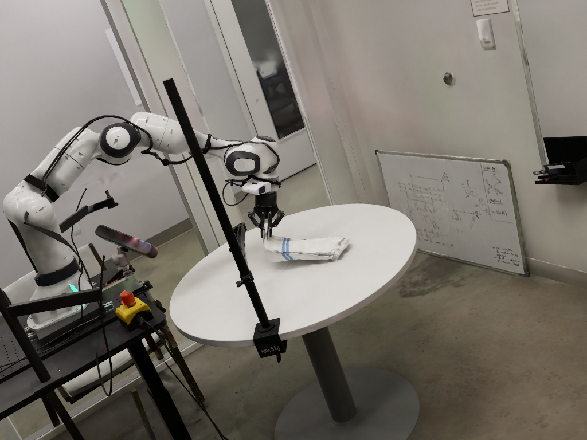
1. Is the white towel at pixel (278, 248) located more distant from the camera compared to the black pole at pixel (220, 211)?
Yes
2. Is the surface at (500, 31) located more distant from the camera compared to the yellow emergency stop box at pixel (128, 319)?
Yes
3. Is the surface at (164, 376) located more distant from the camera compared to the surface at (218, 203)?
Yes
